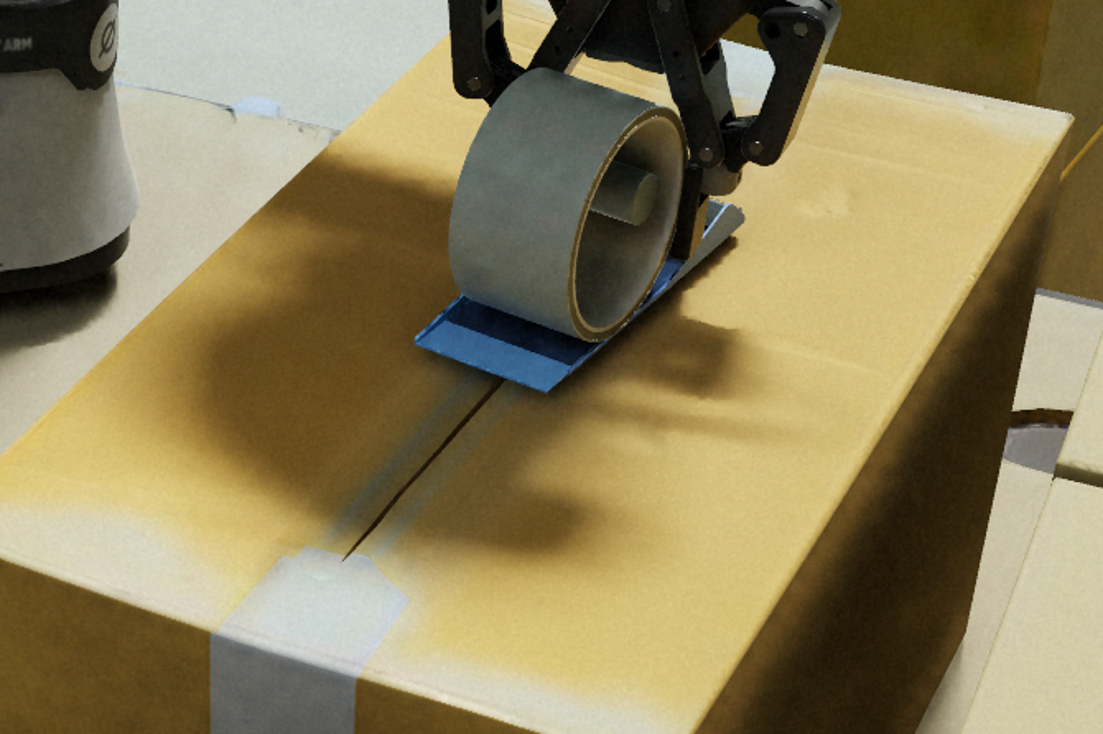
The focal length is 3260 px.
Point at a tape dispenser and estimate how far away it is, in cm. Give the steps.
Pixel: (553, 213)
Endpoints: (538, 390), (635, 97)
Apparent size = √((635 - 538)² + (390 - 97)²) = 309 px
Physical size ≈ 10.7 cm
Distance from the camera = focal length · physical size / apparent size = 3260 · 10.7 / 309 = 112.9 cm
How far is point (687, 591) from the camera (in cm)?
104.8
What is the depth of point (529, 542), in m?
1.067
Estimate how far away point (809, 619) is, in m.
1.113
